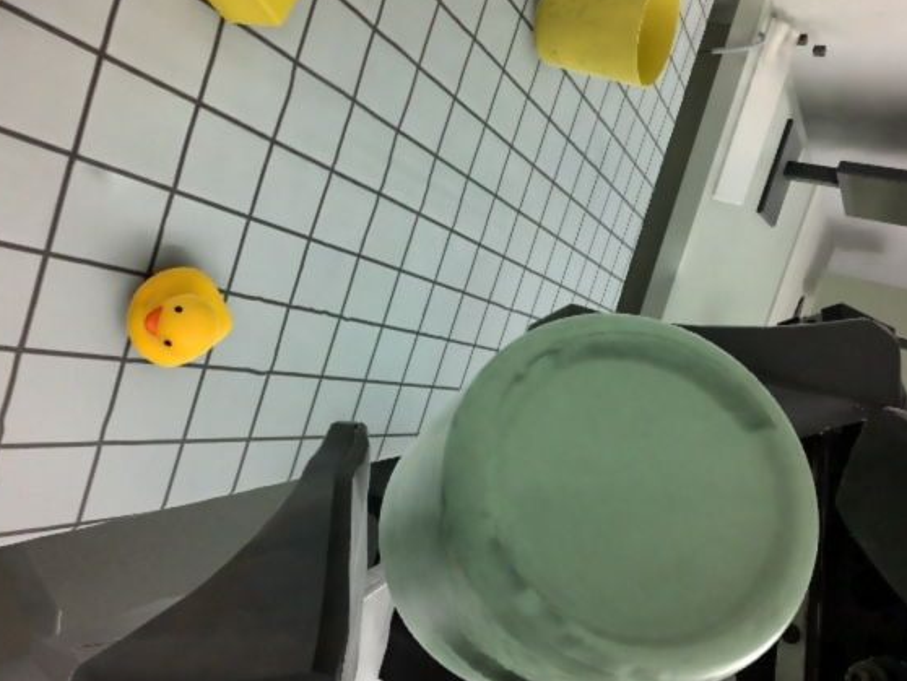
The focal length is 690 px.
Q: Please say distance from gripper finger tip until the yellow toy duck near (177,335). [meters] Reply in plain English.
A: Straight-line range from the fingertips to the yellow toy duck near (177,335): 0.205 m.
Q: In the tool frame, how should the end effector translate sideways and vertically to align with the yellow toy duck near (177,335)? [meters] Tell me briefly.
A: Shift 0.122 m left and 0.046 m down.
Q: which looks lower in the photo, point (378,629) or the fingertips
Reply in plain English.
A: In the photo, point (378,629) appears lower than the fingertips.
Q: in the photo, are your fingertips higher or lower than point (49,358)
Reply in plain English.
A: In the photo, the fingertips appear lower than point (49,358).
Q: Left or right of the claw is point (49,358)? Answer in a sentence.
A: For alignment with point (49,358), the direction of travel is left.
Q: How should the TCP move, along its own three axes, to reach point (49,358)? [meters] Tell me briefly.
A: Shift 0.174 m left, 0.054 m down and 0.155 m forward.
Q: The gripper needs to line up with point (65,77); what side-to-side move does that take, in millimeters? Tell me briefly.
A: Measured left/right from the fingertips, point (65,77) sits 154 mm left.
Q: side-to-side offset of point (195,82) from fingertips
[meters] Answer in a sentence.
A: The off-center distance of point (195,82) from the gripper centerline is 0.117 m left.
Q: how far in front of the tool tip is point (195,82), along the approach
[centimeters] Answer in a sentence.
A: In the gripper's forward direction, the gap from the tips to point (195,82) measures 21.6 cm.
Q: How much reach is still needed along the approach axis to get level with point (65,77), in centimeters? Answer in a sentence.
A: Along the gripper's pointing direction, point (65,77) lies ahead of the fingertips by 17.2 cm.
